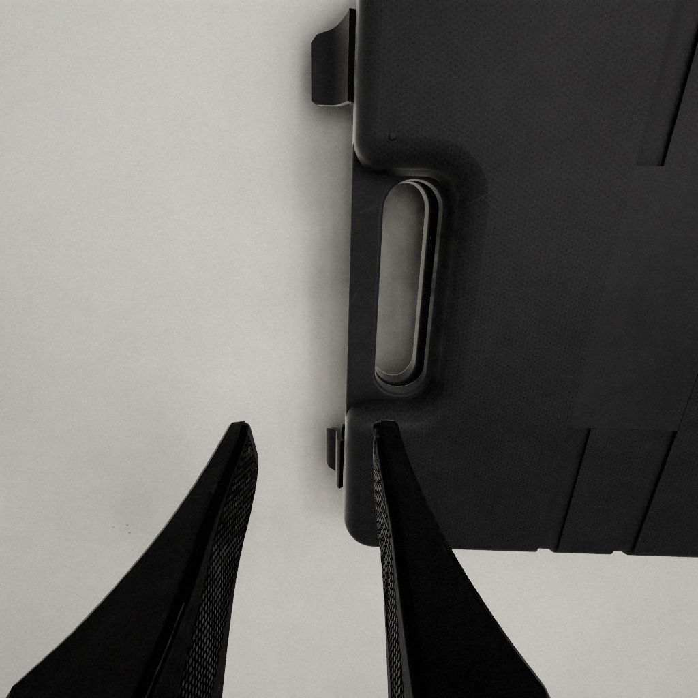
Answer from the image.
> Which has the lower depth value, the point at (240,189) or the point at (615,592)?
The point at (240,189).
> For this image, determine the depth of the point at (488,377).
17.4 cm.
> Depth to the point at (285,465), please.
25.4 cm.
> Say the depth of the point at (536,502).
19.7 cm.
> camera to the point at (311,219) distance pls
20.5 cm.
> Depth of the point at (20,118) from the viewer?
19.1 cm.
